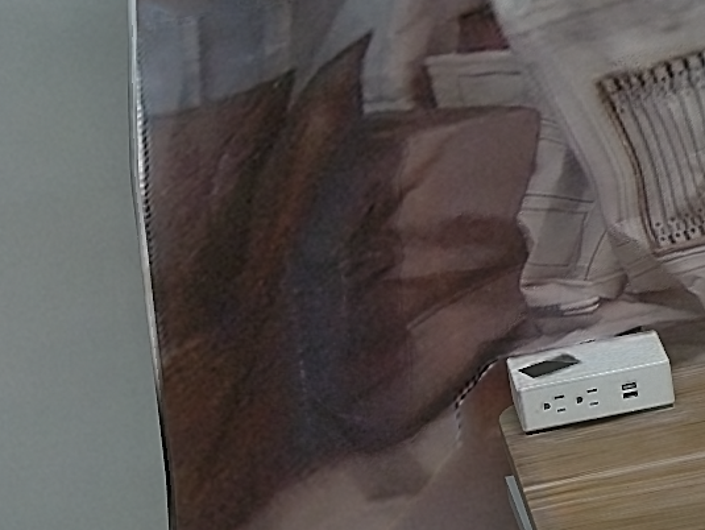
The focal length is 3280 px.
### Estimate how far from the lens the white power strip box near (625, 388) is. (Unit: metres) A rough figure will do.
3.0

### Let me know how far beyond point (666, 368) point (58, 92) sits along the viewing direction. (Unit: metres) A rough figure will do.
0.7

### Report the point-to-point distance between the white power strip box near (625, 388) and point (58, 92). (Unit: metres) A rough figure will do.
1.0

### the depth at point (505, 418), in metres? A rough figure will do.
3.0

